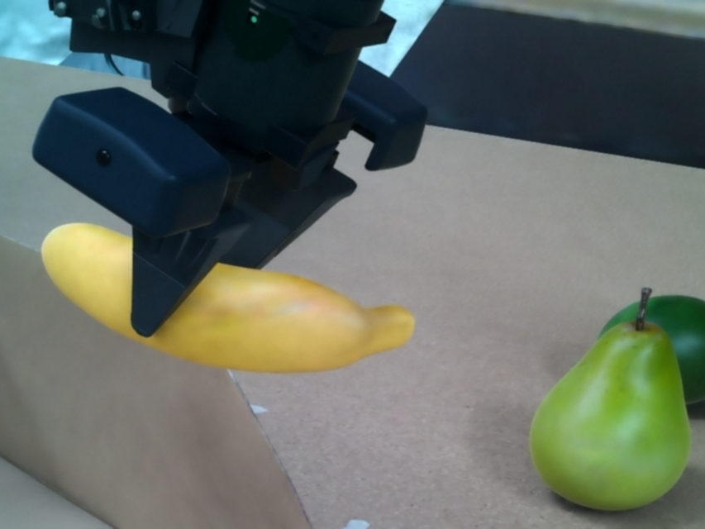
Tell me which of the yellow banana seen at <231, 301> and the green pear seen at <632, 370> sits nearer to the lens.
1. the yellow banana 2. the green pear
1. the yellow banana
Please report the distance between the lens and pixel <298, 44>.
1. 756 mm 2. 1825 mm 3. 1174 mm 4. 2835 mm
1. 756 mm
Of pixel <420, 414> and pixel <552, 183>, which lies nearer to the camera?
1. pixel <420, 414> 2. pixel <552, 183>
1. pixel <420, 414>
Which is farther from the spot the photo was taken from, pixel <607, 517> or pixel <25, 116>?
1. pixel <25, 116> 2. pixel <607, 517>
1. pixel <25, 116>
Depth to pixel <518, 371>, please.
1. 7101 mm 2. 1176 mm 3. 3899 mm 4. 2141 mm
2. 1176 mm
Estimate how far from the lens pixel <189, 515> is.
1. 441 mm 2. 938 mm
2. 938 mm
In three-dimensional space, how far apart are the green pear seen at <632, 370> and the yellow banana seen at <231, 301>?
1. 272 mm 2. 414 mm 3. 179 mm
1. 272 mm
